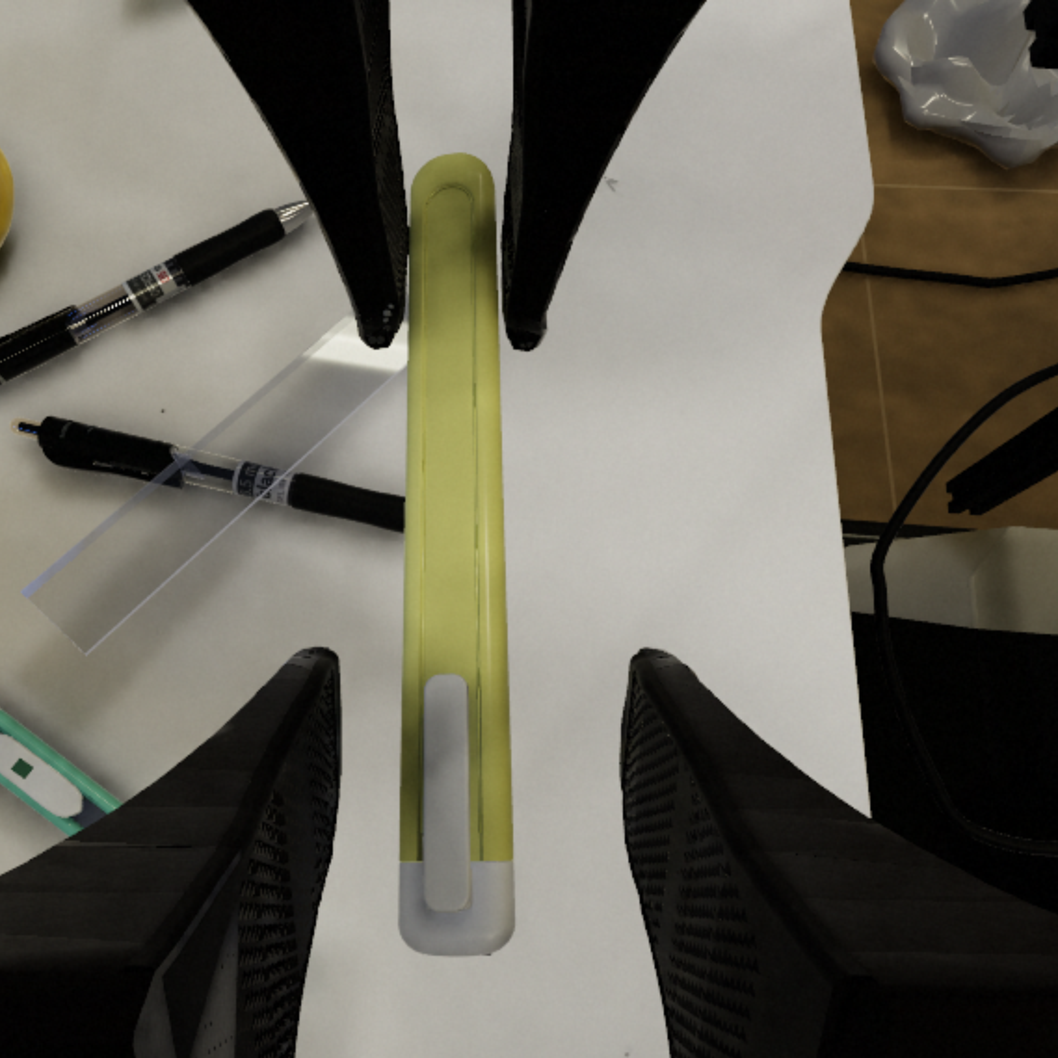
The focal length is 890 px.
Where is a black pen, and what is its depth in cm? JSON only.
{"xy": [242, 237], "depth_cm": 30.6}
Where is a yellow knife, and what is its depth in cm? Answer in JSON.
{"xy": [458, 839], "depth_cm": 11.3}
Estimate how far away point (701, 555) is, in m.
0.286
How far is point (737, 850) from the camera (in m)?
0.071
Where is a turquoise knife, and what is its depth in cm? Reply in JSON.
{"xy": [58, 800], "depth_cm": 24.8}
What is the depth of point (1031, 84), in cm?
118.7
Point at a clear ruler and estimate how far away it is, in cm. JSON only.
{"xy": [261, 447], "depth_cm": 28.2}
